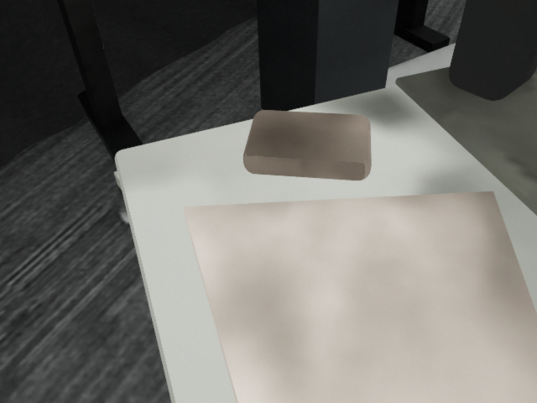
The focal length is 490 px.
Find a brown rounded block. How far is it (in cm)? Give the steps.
Position in the image: (292, 150)
Endpoints: (246, 142), (370, 148)
Size in pixels = √((370 − 246)² + (148 − 142)²) = 124 px
Real size ≈ 4.8 cm
Depth = focal length × real size / size in pixels = 490 × 4.8 / 124 = 19.0 cm
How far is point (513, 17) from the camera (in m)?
0.193
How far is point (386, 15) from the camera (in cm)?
66.7
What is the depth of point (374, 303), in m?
0.140
